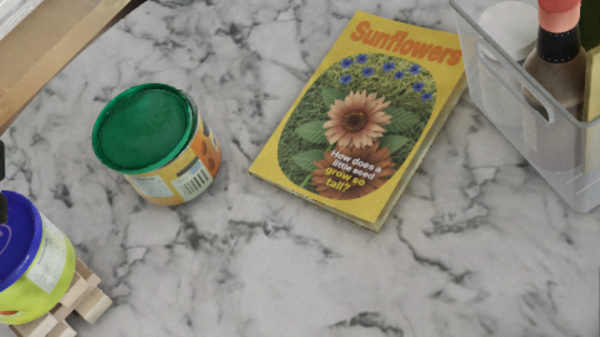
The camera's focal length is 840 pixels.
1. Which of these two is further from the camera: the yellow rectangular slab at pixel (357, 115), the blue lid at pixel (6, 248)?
yellow rectangular slab
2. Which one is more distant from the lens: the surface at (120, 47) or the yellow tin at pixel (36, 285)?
surface at (120, 47)
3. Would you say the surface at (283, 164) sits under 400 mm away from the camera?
No.
